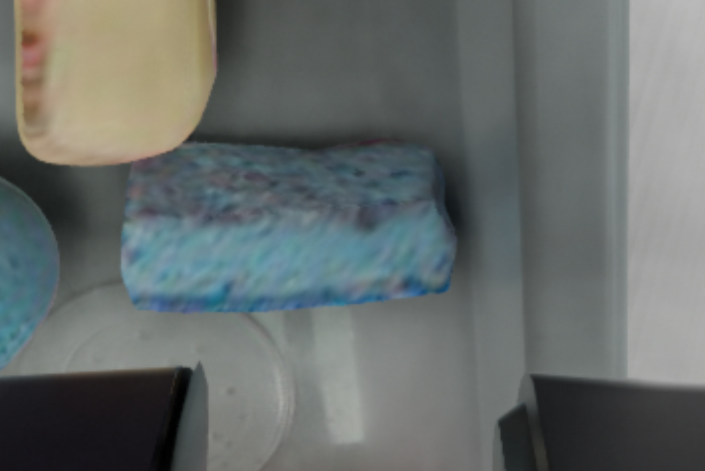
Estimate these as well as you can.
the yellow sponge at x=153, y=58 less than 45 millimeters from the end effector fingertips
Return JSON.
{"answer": false}

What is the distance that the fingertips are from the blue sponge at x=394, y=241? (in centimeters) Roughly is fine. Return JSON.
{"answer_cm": 8}

